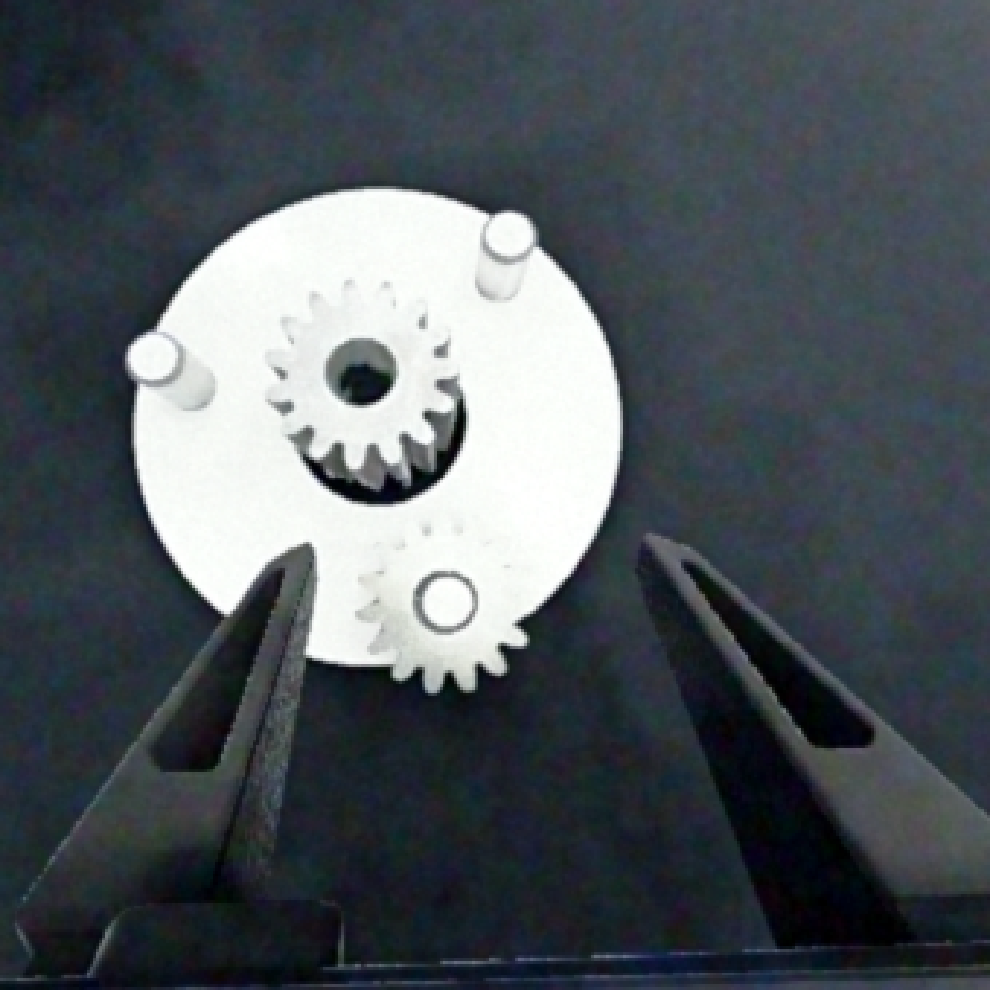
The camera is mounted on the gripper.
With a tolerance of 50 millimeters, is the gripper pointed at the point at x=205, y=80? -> Nope
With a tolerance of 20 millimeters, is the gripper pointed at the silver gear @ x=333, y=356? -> Nope
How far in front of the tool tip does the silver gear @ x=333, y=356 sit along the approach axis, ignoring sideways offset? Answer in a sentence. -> The forward distance from the fingertips along the tool axis to the silver gear @ x=333, y=356 is 33 millimeters.
